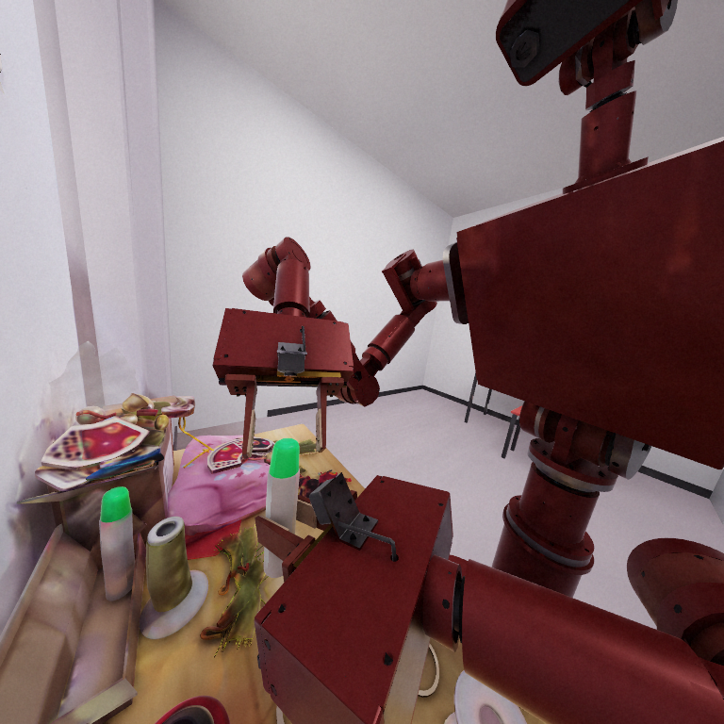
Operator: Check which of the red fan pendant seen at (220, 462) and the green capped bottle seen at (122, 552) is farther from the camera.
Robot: Looks like the red fan pendant.
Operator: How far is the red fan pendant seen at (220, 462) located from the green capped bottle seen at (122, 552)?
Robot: My estimate is 0.150 m.
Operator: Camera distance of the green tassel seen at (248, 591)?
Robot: Close to 0.289 m.
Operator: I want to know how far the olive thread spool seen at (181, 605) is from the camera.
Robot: It's roughly 0.262 m from the lens.
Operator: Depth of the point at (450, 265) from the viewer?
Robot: Somewhere near 0.402 m.
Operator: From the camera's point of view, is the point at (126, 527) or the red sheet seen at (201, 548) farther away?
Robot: the red sheet seen at (201, 548)
